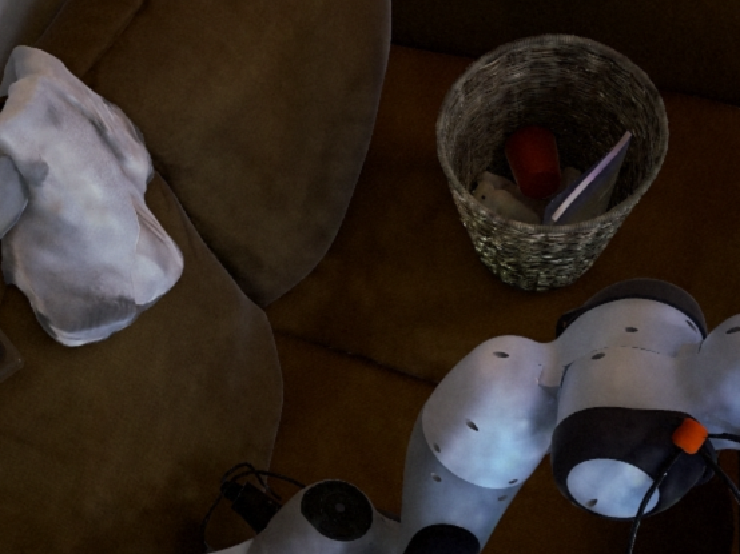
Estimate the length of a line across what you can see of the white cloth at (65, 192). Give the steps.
Real size ≈ 21.6 cm
Opposite edges: (1, 248), (138, 129)
Apparent size = √((138 − 1)² + (248 − 129)²) = 181 px
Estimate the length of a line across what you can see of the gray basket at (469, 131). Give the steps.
Real size ≈ 29.6 cm
Opposite edges: (472, 241), (614, 50)
Apparent size = √((614 − 472)² + (241 − 50)²) = 238 px
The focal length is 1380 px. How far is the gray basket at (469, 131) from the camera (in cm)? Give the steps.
Depth = focal length × real size ÷ apparent size = 1380 × 29.6 ÷ 238 = 171.6 cm
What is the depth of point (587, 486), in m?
1.053
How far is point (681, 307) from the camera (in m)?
1.125
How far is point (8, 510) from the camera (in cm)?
142.8
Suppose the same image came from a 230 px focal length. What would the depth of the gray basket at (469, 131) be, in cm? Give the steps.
Depth = focal length × real size ÷ apparent size = 230 × 29.6 ÷ 238 = 28.6 cm
